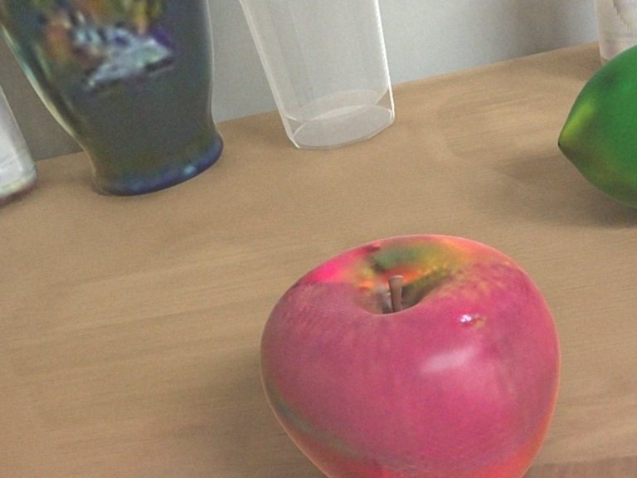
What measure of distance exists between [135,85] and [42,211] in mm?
111

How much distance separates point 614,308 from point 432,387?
13.5 cm

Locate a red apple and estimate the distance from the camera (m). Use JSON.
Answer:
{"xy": [437, 402], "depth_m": 0.199}

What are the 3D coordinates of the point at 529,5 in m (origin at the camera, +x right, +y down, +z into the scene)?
(0.130, -0.144, 0.549)

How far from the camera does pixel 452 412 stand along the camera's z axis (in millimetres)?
200

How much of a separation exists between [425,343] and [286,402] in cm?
4.0

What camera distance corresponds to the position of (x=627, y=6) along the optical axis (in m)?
0.456

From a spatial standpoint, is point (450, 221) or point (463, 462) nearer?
point (463, 462)

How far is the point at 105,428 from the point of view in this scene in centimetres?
31.9

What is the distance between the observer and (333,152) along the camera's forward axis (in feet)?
1.641

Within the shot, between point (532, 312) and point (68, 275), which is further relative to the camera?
point (68, 275)

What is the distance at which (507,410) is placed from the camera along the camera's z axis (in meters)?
0.204

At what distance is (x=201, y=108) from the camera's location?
1.681 feet

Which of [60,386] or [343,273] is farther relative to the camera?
[60,386]

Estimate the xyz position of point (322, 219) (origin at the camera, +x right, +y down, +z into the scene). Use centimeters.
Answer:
(0.2, -0.9, 42.7)

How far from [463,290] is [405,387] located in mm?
29

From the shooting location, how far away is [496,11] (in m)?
0.552

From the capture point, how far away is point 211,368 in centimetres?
33.7
